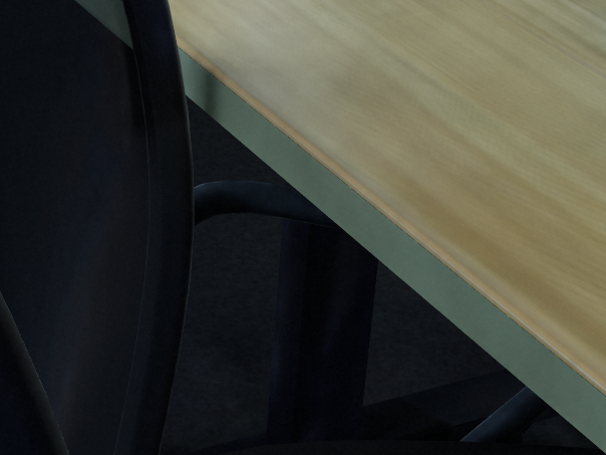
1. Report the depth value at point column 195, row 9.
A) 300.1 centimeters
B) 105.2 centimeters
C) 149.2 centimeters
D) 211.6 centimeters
B) 105.2 centimeters
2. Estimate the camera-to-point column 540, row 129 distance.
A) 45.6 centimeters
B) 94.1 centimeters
B) 94.1 centimeters
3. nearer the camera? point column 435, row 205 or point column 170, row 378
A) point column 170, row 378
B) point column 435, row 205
B) point column 435, row 205
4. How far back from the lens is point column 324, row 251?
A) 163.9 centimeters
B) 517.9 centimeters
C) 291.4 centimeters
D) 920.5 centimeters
A) 163.9 centimeters
